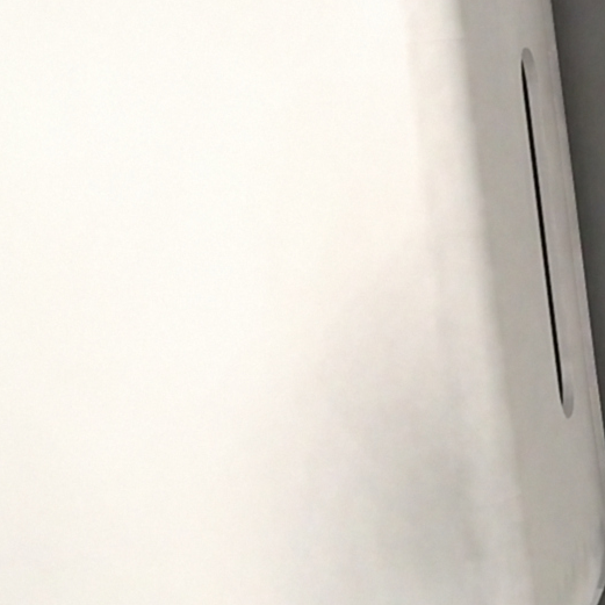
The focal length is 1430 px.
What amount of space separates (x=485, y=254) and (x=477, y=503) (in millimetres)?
37

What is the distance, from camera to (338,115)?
0.213 meters

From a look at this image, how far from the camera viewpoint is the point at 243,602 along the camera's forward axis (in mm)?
228

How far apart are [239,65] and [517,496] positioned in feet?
0.256

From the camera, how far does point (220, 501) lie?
22.6 centimetres

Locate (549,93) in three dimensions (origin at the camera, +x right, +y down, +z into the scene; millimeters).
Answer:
(50, -42, 286)

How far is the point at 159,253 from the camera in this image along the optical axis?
223 millimetres

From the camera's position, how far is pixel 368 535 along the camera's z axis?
22.1 centimetres

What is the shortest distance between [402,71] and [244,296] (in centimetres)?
4.2

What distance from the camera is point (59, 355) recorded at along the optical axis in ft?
0.754

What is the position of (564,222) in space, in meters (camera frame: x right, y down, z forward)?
(0.053, -0.016, 0.288)

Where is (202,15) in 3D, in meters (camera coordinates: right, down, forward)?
(-0.015, -0.044, 0.216)

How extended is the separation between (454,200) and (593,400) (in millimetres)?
101

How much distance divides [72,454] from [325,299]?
49 mm

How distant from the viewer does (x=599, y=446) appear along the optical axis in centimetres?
30.0

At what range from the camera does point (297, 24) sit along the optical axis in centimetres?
21.2

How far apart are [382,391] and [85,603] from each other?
0.200 feet

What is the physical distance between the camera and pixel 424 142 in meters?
0.210
